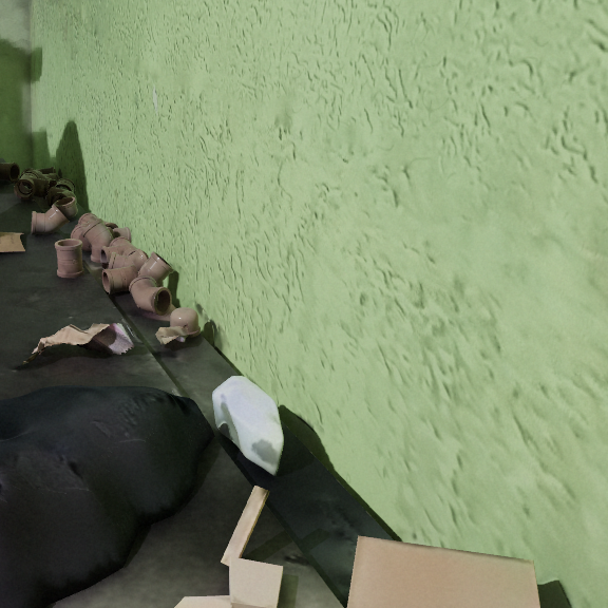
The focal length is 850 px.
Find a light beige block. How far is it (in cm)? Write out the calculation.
Location: (258, 575)
Edge pixels: (229, 581), (280, 587)
Span in the image = √((280 − 229)² + (587 − 581)²) = 51 px
Real span ≈ 3.2 cm
Depth = focal length × real span ÷ span in the image = 850 × 3.2 ÷ 51 = 53.3 cm
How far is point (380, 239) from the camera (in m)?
0.65
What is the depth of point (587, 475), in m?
0.48
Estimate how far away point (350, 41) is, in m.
0.66
